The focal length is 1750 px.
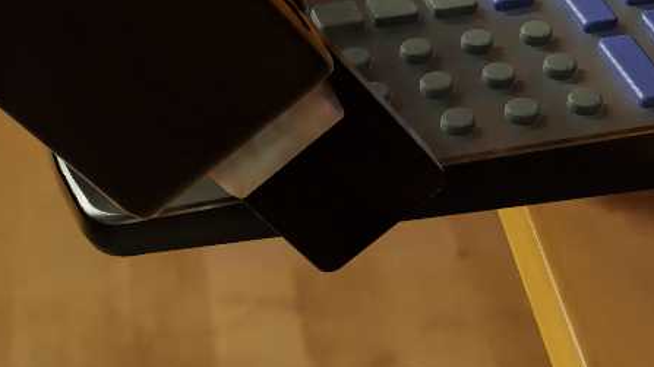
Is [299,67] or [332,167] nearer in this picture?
[299,67]

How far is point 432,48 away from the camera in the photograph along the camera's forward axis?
0.272 meters

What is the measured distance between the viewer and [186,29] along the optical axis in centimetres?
17.2

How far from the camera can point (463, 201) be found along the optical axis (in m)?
0.256

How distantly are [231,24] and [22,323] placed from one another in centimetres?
44.2

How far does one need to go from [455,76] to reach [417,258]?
1.212 ft

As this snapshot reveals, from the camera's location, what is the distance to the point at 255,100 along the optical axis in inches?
7.09

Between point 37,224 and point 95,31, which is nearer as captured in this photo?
point 95,31

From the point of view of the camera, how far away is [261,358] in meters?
0.590

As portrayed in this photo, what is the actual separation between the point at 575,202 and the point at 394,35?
0.456 ft

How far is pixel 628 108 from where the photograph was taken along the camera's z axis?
26.2cm

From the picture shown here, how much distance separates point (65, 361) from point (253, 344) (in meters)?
0.063

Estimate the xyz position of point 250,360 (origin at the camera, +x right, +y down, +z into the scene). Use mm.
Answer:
(-26, 60, 589)

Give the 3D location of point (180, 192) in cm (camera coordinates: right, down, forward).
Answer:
(-1.5, 0.1, 18.6)

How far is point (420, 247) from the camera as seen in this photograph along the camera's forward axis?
25.21 inches

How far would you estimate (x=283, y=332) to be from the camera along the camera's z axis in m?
0.601

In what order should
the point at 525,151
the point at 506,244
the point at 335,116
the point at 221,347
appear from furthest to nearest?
the point at 506,244 → the point at 221,347 → the point at 525,151 → the point at 335,116

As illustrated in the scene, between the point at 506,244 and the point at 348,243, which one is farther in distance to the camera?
the point at 506,244

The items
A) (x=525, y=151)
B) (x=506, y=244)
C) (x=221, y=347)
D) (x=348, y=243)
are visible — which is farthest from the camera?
(x=506, y=244)

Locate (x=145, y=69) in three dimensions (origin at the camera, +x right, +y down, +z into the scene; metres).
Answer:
(-0.018, -0.011, 0.173)

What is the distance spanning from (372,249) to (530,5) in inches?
14.09

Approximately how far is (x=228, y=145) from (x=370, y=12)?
0.338ft

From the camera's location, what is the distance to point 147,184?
18.2 cm
